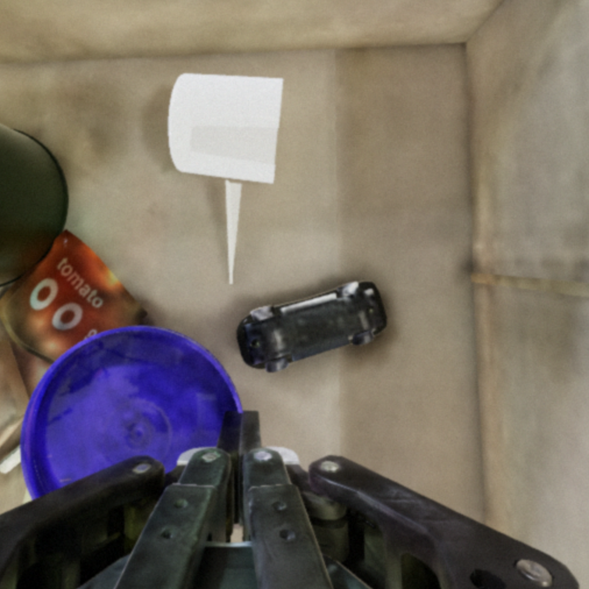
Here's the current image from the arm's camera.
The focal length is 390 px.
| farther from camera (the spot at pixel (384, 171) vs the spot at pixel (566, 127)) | the spot at pixel (384, 171) |
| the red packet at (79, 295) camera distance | 193 millimetres |
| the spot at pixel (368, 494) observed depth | 107 millimetres |
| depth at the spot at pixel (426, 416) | 218 millimetres |
